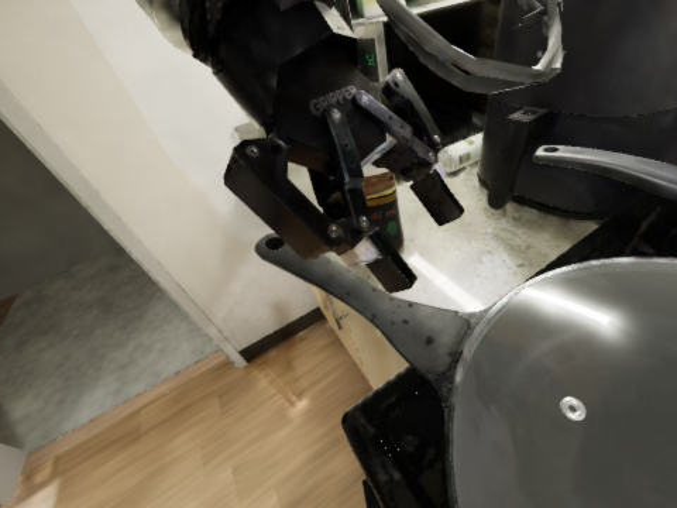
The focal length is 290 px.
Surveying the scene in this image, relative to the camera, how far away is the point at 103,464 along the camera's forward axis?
4.097 feet

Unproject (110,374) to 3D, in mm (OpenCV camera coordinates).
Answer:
(-1097, 597, 1587)

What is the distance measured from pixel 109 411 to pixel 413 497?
1721 millimetres

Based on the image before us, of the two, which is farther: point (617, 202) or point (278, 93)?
point (617, 202)

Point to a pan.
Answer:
(439, 350)

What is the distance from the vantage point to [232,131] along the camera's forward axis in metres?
0.908

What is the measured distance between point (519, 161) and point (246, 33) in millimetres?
379

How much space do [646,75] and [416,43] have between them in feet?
1.218

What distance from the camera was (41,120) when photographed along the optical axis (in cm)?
74.7

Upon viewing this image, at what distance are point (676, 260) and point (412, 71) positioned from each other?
1.536ft

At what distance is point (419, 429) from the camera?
0.215m

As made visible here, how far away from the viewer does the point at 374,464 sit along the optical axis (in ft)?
0.660

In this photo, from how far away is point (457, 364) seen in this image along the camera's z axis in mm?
169

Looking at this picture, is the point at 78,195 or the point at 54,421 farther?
the point at 54,421

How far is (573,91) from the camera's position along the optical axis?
0.321 meters

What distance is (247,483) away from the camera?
1.048 metres

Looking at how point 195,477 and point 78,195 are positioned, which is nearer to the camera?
point 78,195

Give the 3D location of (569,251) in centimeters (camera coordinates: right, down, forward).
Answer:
(25.7, -0.2, 29.0)
